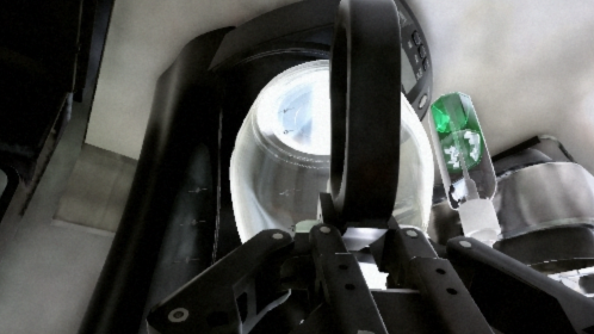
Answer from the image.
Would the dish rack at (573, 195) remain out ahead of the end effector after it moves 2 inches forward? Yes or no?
Yes.
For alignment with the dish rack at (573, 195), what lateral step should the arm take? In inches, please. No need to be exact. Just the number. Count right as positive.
+9
